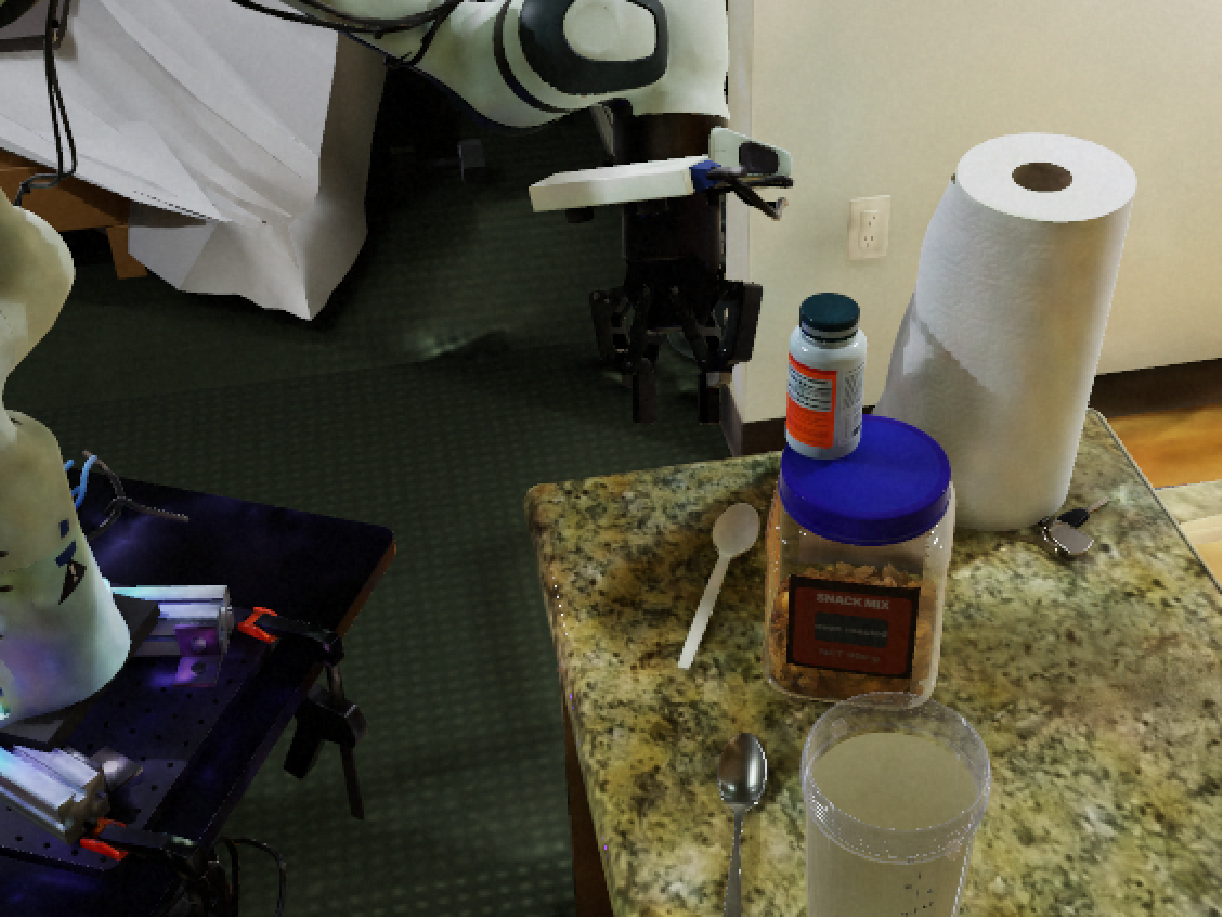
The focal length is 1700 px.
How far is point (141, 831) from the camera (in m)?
1.333
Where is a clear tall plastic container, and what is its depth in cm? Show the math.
Location: (919, 816)
Endpoints: (806, 848), (972, 848)
Span in pixels = 972 - 806 = 166 px
Real span: about 8.8 cm
Depth = focal length * real span / span in pixels = 1700 * 8.8 / 166 = 90.1 cm
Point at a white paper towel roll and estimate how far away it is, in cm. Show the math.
Location: (1030, 211)
Endpoints: (907, 306), (1100, 351)
Span in pixels = sqrt((1100 - 907)^2 + (351 - 306)^2) = 198 px
Real span: about 14.9 cm
Depth = focal length * real span / span in pixels = 1700 * 14.9 / 198 = 127.9 cm
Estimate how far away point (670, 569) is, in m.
1.296
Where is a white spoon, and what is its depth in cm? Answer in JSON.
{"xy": [735, 519], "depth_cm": 133.2}
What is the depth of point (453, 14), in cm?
126.6
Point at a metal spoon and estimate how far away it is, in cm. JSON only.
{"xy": [746, 768], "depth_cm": 112.6}
